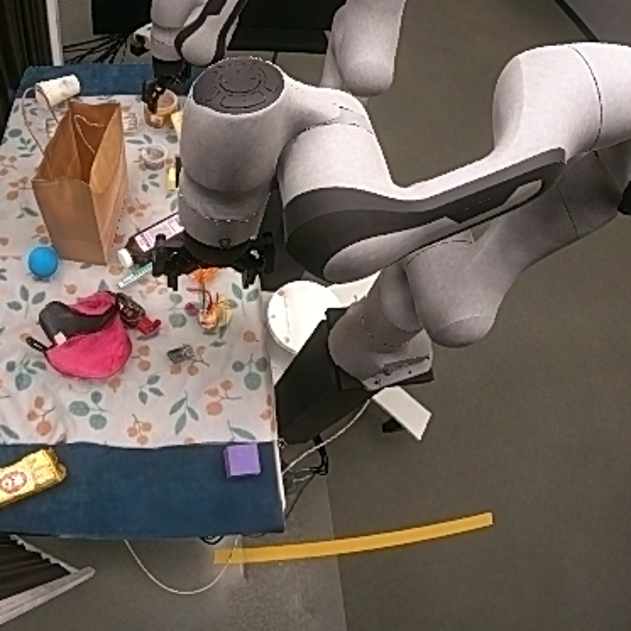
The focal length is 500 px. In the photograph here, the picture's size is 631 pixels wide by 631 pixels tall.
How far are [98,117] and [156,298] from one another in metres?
0.369

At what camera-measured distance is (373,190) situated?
1.209 feet

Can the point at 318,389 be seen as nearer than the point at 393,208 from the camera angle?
No

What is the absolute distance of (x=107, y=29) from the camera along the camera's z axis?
2182 millimetres

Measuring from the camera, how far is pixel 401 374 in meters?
0.989

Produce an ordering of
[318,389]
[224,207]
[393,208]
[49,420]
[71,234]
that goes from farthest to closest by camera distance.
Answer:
1. [318,389]
2. [71,234]
3. [49,420]
4. [224,207]
5. [393,208]

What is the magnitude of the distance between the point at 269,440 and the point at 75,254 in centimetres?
51.8

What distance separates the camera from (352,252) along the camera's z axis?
370 millimetres

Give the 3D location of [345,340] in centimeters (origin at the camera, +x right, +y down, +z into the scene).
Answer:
(5.6, 4.7, 92.8)

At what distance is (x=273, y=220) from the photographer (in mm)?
1390

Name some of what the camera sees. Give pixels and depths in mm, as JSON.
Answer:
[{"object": "colourful feather toy", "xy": [215, 312], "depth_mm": 873}, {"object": "brown paper bag", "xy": [82, 163], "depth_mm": 944}]

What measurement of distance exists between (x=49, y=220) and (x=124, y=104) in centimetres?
49.8

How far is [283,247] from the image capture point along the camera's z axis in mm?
1438

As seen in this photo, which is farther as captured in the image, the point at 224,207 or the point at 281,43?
the point at 281,43

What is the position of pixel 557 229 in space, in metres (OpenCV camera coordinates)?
(0.314, -0.101, 0.589)

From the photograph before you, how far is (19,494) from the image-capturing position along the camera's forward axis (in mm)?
681

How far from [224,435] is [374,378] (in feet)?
1.006

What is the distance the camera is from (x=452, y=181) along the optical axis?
1.230 ft
